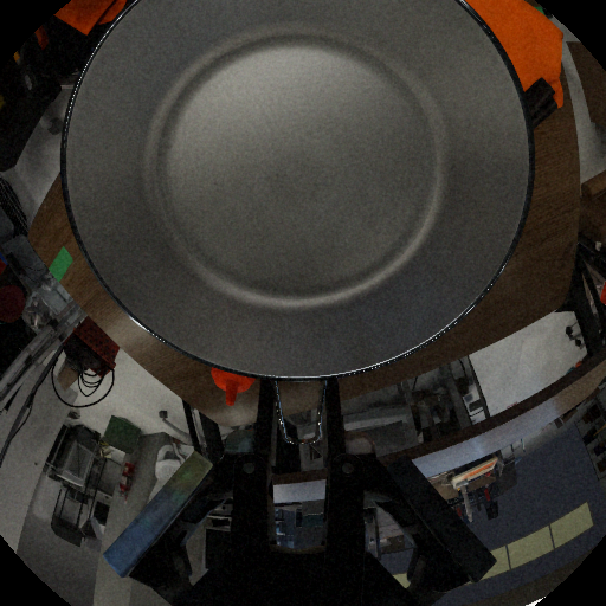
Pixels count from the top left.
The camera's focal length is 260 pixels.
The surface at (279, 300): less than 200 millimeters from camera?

yes

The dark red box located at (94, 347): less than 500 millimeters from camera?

no

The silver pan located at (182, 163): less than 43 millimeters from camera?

no

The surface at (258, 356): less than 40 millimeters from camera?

no

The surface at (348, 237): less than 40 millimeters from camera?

no

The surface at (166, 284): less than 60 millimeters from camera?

no

